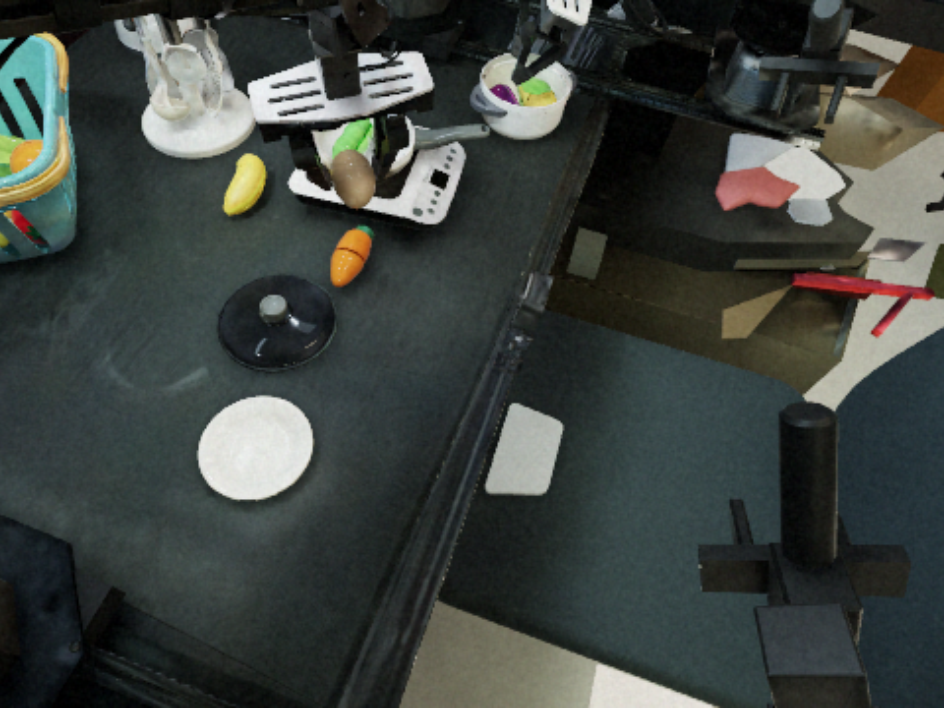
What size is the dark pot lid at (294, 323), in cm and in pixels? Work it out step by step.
True span ≈ 11.9 cm
Edge pixels: (218, 323), (338, 323)
Span in pixels = 338 - 218 = 120 px
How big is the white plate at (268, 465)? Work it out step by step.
True span ≈ 10.0 cm
Edge pixels: (198, 449), (312, 449)
Span in pixels = 312 - 198 = 114 px
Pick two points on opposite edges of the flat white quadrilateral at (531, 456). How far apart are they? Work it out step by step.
True span ≈ 7.6 cm
Edge pixels: (497, 446), (554, 463)
Span in pixels = sqrt((554 - 497)^2 + (463 - 446)^2) = 59 px
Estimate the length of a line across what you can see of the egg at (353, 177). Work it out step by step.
True span ≈ 5.6 cm
Edge pixels: (353, 149), (353, 207)
Span in pixels = 207 - 149 = 58 px
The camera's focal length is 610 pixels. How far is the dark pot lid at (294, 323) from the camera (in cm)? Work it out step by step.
Depth = focal length * true span / span in pixels = 610 * 11.9 / 120 = 60.5 cm
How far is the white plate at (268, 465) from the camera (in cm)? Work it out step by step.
Depth = focal length * true span / span in pixels = 610 * 10.0 / 114 = 53.5 cm
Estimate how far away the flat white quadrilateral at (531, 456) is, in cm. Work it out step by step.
Depth = focal length * true span / span in pixels = 610 * 7.6 / 59 = 78.6 cm
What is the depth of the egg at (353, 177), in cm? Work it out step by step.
Depth = focal length * true span / span in pixels = 610 * 5.6 / 58 = 58.9 cm
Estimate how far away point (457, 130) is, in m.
0.714
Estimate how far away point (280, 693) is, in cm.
45.9
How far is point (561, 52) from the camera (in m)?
0.698
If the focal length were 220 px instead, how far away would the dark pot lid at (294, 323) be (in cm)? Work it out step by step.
Depth = focal length * true span / span in pixels = 220 * 11.9 / 120 = 21.8 cm
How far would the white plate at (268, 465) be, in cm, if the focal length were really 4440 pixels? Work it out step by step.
Depth = focal length * true span / span in pixels = 4440 * 10.0 / 114 = 389.5 cm
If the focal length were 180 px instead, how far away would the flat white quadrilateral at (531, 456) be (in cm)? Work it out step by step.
Depth = focal length * true span / span in pixels = 180 * 7.6 / 59 = 23.2 cm
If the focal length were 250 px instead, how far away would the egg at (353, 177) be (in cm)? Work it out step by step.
Depth = focal length * true span / span in pixels = 250 * 5.6 / 58 = 24.1 cm
